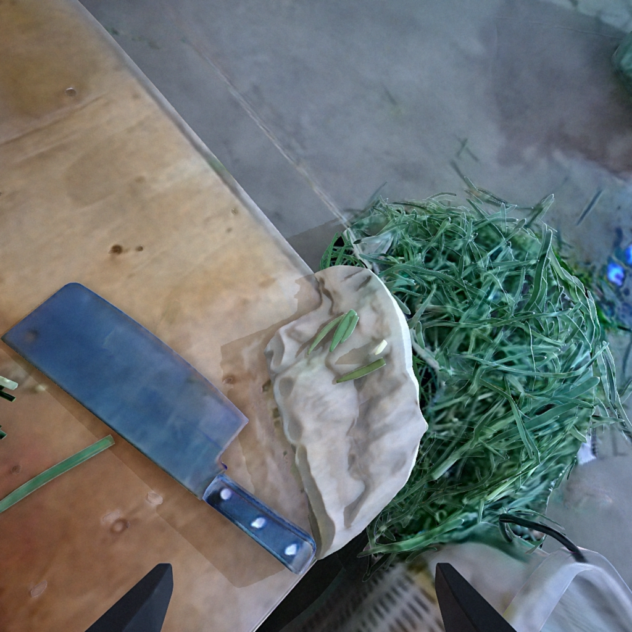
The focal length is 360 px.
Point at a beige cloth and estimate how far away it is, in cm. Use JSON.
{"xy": [320, 394], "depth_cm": 28.6}
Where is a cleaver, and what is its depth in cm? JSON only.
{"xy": [131, 380], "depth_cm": 26.5}
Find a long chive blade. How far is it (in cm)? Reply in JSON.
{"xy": [11, 498], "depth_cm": 23.5}
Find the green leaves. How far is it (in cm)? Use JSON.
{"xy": [508, 370], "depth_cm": 45.7}
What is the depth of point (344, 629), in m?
0.462
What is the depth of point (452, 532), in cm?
47.7
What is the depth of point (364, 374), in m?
0.301
